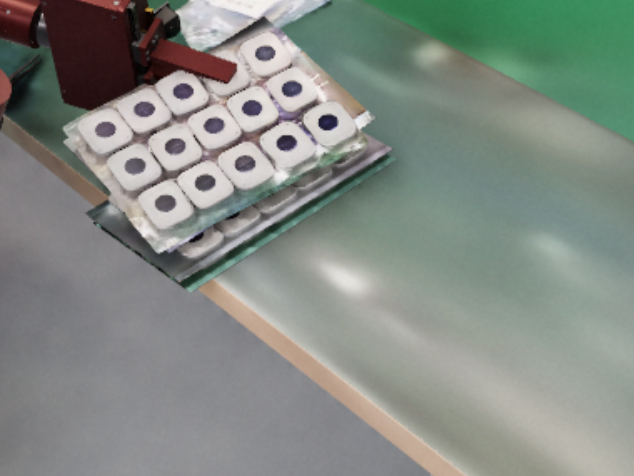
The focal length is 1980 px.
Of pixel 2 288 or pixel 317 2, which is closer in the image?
pixel 317 2

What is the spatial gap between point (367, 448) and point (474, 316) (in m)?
1.109

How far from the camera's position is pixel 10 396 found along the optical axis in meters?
2.923

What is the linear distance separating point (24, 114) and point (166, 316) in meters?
1.037

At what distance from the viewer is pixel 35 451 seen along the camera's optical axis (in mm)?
2808

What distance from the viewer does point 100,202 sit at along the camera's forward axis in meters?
1.854

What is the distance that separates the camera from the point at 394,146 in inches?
70.22

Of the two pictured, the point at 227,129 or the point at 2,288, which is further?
the point at 2,288

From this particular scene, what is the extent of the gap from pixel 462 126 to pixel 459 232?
161mm

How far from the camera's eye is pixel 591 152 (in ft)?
5.589

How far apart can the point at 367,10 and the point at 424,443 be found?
65.3cm

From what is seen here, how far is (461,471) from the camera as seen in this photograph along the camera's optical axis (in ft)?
4.684

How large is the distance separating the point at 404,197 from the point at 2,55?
57.8 cm

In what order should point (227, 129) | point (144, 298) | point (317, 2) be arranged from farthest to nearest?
point (144, 298)
point (317, 2)
point (227, 129)

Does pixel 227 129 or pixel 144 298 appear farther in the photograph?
pixel 144 298

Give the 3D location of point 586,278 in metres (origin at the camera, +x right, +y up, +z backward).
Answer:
(0.214, -0.032, -1.568)

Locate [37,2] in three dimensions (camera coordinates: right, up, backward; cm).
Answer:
(-25.3, 21.3, -180.2)

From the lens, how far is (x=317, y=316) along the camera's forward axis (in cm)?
161.0

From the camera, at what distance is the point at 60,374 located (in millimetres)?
2936

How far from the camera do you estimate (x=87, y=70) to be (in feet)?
5.929

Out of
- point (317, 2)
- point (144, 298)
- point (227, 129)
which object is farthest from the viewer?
point (144, 298)

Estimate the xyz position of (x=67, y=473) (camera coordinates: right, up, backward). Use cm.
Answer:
(-34.3, -32.4, -275.4)

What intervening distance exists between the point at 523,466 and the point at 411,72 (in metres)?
0.566
